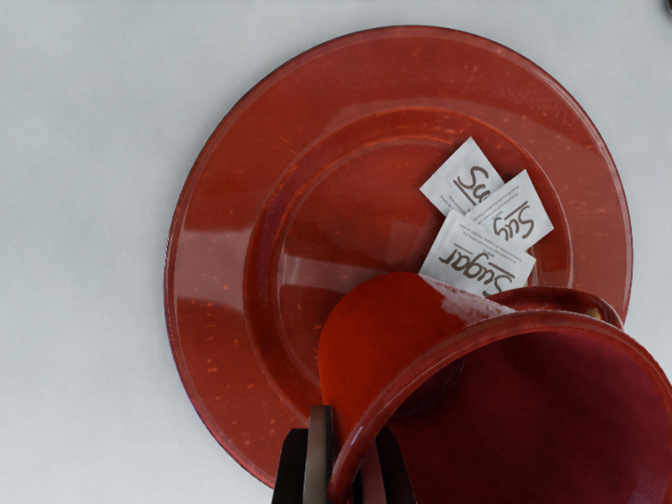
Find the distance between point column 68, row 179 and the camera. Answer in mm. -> 129 mm
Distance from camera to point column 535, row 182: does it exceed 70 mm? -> yep
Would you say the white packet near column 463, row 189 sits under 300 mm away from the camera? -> yep
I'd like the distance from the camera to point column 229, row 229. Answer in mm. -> 127 mm
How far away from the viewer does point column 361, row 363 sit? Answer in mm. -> 75 mm
